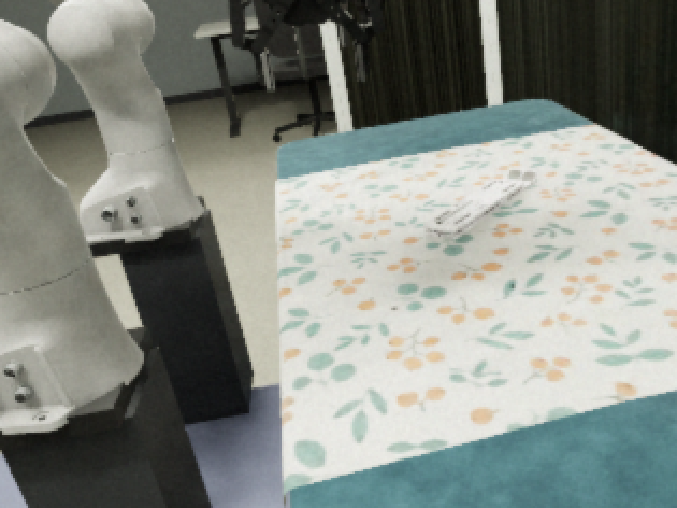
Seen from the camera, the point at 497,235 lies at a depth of 1003 millimeters.
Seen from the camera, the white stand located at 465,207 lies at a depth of 1082 millimeters.
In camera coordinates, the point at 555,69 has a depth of 2056 millimeters.
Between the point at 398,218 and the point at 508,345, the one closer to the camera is the point at 508,345.
